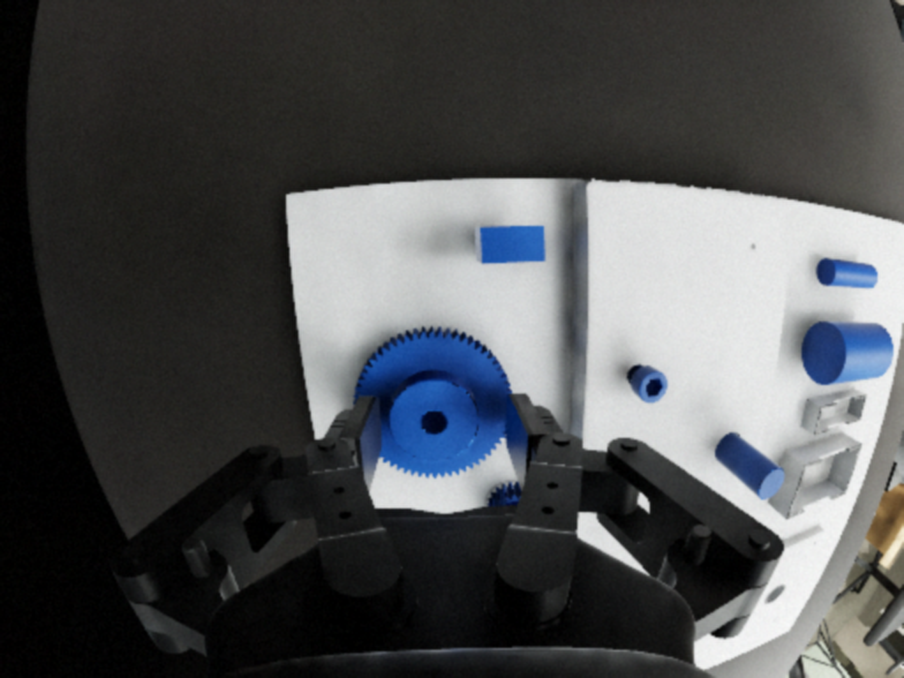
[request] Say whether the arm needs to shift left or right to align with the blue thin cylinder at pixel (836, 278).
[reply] Right
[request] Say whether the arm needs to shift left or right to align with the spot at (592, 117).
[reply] Right
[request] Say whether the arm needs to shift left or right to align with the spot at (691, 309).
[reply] Right
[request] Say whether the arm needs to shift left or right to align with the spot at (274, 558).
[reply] Left
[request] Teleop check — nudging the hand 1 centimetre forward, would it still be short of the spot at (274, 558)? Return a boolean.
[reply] True
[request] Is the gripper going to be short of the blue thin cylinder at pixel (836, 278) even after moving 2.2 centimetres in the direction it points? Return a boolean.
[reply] False
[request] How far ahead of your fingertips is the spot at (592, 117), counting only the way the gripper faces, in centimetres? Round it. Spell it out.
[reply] Three centimetres
